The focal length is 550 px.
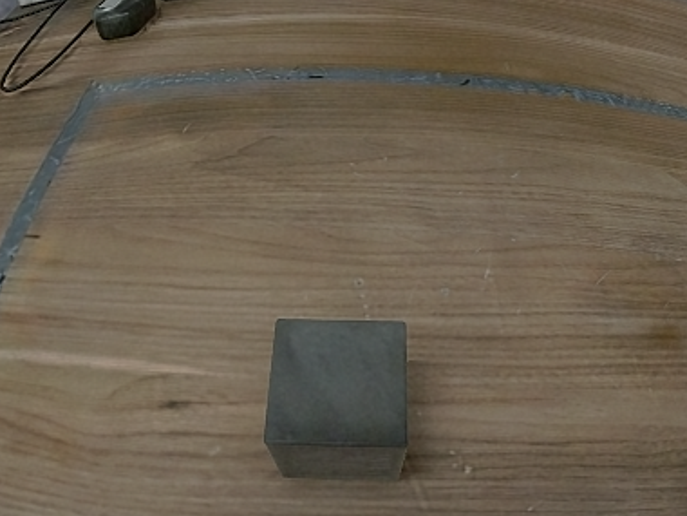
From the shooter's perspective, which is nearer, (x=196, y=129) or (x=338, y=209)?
(x=338, y=209)

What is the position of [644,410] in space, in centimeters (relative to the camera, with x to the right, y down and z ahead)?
(15.1, 7.3, 23.7)

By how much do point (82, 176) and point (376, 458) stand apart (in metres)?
0.28

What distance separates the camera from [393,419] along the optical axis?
0.19 m

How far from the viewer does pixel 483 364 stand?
0.26 m

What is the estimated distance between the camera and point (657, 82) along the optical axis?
16.22 inches

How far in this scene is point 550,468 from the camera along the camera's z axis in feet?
0.73

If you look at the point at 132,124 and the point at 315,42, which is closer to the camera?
the point at 132,124

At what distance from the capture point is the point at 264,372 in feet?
0.84

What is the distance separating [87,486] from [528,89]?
39.2 centimetres

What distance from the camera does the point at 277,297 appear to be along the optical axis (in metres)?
0.28

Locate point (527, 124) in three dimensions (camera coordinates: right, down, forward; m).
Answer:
(0.128, -0.097, 0.366)

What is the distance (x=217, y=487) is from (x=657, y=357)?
0.23 meters

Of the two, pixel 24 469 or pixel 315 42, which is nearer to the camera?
pixel 24 469

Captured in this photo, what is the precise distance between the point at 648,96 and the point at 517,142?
6.04 inches

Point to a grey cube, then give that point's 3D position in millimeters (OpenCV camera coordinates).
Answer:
(328,381), at (-6, 45, 197)

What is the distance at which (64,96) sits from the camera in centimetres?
40.9

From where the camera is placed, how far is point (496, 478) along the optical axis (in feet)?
0.72
